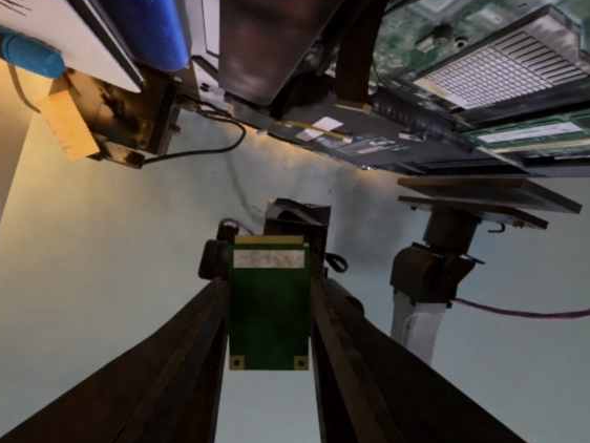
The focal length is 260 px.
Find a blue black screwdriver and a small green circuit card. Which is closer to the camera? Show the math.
Blue black screwdriver: pixel (20, 51), depth ~ 14.8 cm
Small green circuit card: pixel (281, 340), depth ~ 9.6 cm
Depths: 9.6 < 14.8
Answer: small green circuit card
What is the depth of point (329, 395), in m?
0.072
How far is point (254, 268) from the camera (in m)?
0.095
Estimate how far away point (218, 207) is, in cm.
45.9
